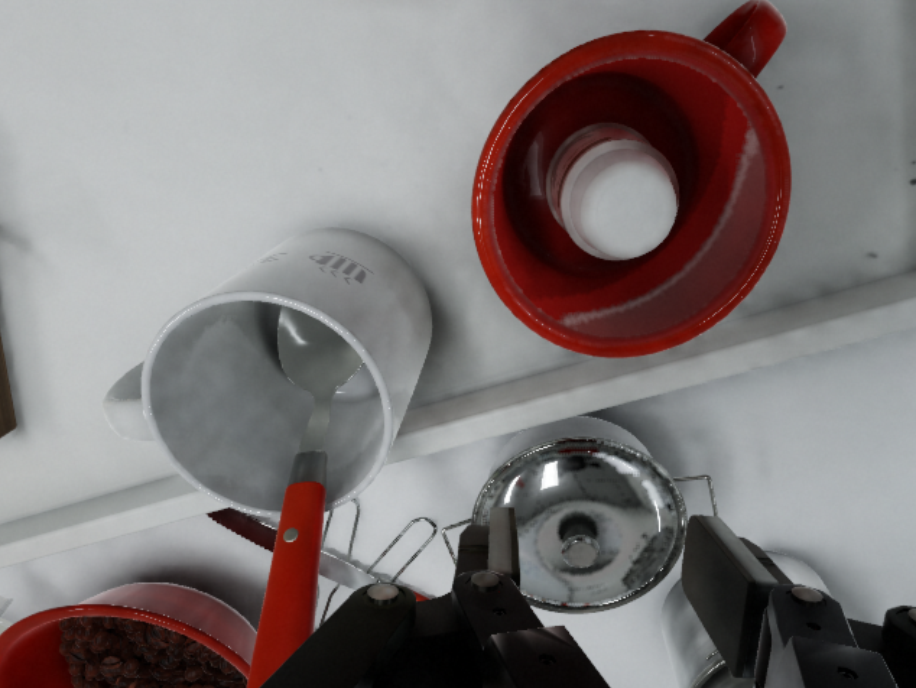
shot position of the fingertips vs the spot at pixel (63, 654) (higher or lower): higher
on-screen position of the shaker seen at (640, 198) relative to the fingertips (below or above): above
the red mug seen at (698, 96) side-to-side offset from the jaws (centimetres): right by 3.8
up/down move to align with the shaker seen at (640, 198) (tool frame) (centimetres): up by 8.9
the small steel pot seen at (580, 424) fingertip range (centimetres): 13.4
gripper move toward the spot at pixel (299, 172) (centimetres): left by 10.6, up by 10.6, forward by 12.3
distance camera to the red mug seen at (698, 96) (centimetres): 20.2
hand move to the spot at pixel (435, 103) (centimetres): left by 4.9, up by 13.0, forward by 11.5
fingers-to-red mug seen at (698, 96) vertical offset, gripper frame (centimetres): up by 12.2
